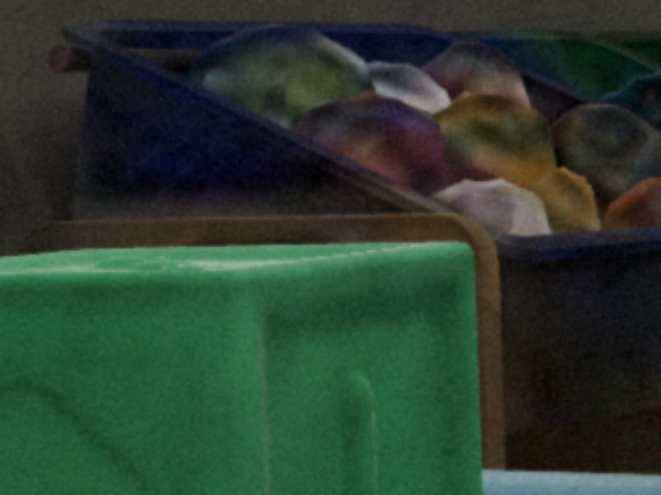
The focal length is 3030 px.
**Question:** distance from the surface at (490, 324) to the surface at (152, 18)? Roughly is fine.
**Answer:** 0.4 meters

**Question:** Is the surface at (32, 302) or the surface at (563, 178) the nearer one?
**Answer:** the surface at (32, 302)

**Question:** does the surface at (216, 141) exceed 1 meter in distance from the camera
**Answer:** yes

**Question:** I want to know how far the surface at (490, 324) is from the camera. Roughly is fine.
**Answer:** 1.5 meters

